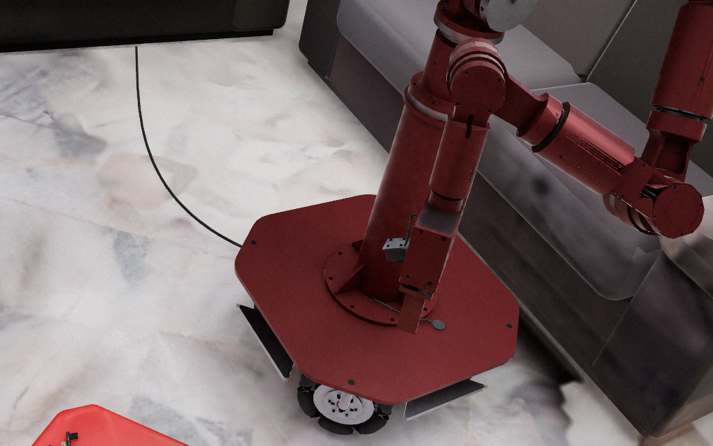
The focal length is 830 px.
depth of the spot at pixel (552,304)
208 cm
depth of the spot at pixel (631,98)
224 cm
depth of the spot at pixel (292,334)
162 cm
